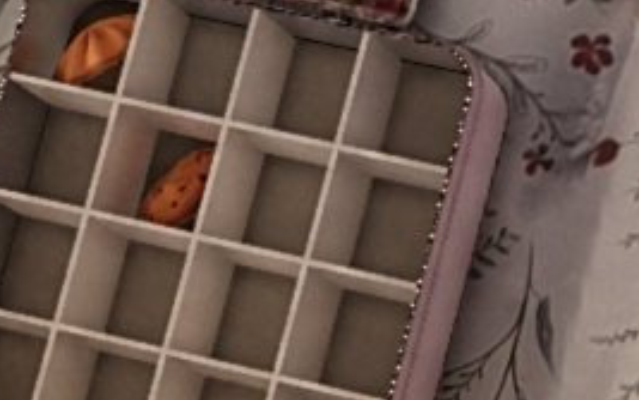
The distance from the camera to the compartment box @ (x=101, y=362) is 1.76 metres.
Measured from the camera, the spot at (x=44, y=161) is 1.78 metres away.
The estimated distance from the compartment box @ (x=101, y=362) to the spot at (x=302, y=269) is 0.11 metres.
